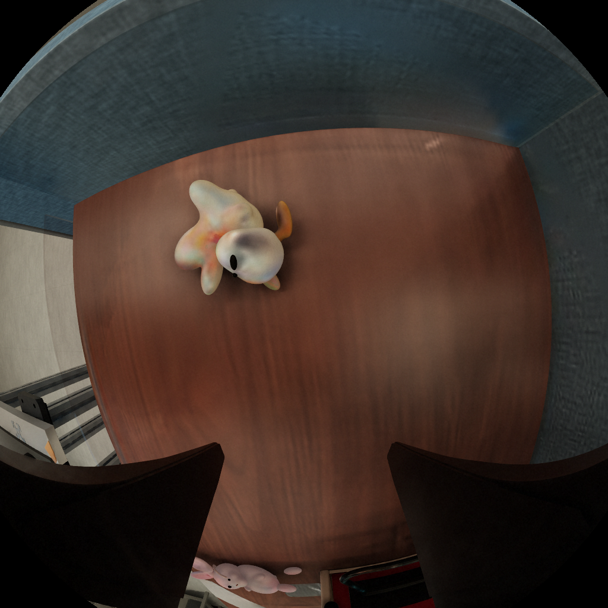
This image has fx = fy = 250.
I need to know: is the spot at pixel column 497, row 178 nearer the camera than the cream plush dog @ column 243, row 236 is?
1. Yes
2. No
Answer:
2.
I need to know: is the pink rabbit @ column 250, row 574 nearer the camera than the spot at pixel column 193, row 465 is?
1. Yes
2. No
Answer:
2.
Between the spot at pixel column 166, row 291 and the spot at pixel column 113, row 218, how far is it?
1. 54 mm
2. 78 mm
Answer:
2.
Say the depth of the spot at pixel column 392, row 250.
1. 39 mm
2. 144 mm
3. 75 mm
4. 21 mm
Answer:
2.
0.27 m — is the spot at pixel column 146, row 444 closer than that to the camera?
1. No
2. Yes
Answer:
2.
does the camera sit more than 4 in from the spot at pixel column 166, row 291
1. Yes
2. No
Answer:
1.
